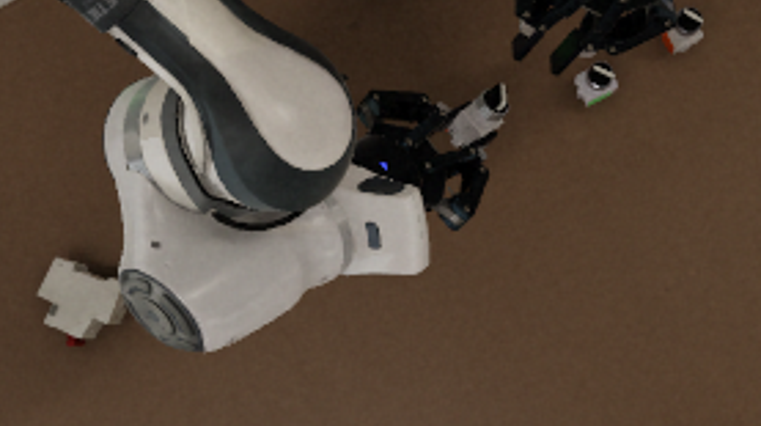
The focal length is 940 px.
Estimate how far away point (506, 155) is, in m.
0.984
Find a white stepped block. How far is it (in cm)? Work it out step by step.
Location: (72, 306)
Edge pixels: (41, 287), (114, 324)
Apparent size = sqrt((114 - 41)^2 + (324 - 287)^2) = 82 px
Real size: about 7.9 cm
Distance = focal length * real size / apparent size = 940 * 7.9 / 82 = 90.6 cm
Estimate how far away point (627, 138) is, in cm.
98.8
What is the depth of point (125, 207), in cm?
59.3
